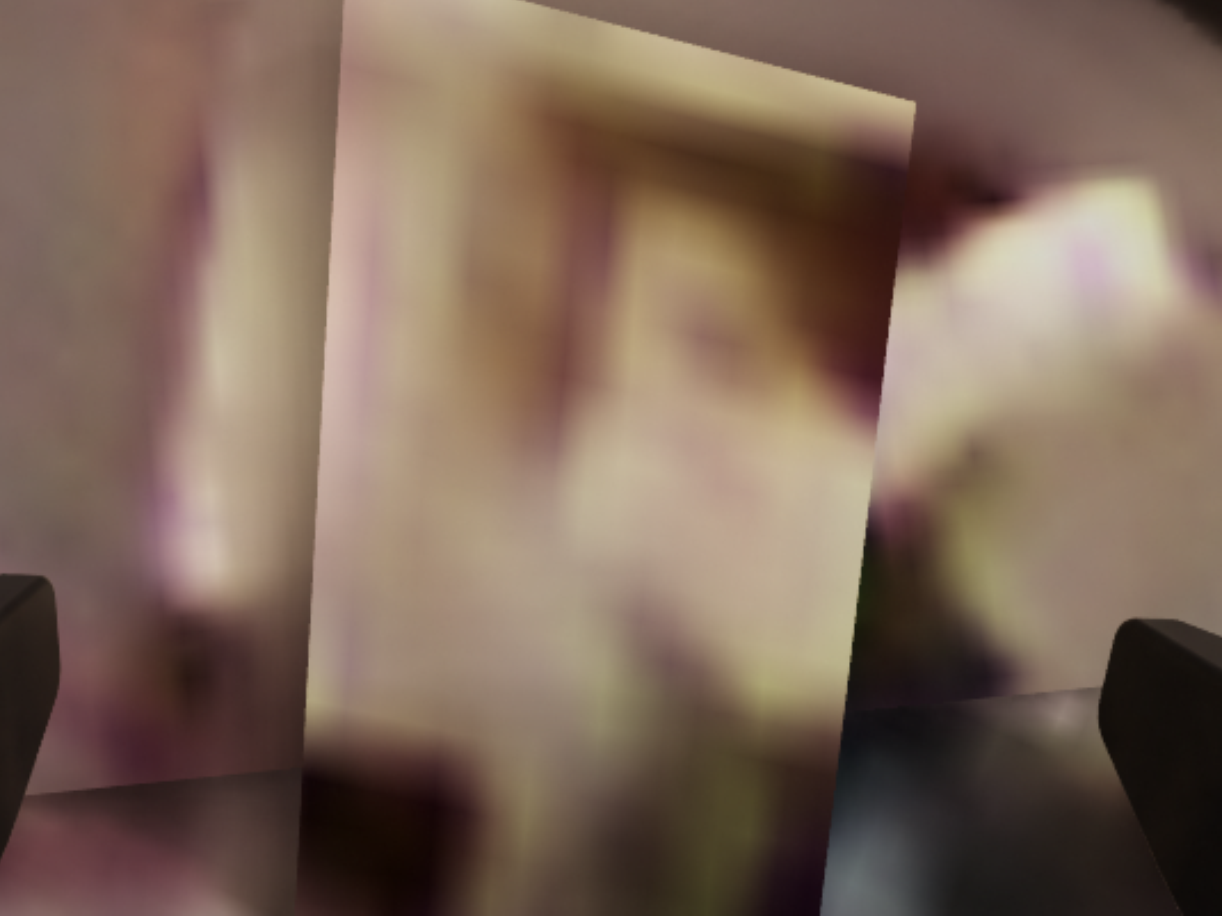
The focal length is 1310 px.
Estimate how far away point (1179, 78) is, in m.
0.16
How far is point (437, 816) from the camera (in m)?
0.14
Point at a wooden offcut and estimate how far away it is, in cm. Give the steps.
Pixel: (551, 186)
Endpoints: (319, 435), (872, 465)
Apparent size = sqrt((872 - 319)^2 + (465 - 435)^2) = 554 px
True size: about 5.9 cm
Depth = focal length * true size / apparent size = 1310 * 5.9 / 554 = 14.0 cm
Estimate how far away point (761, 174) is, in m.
0.14
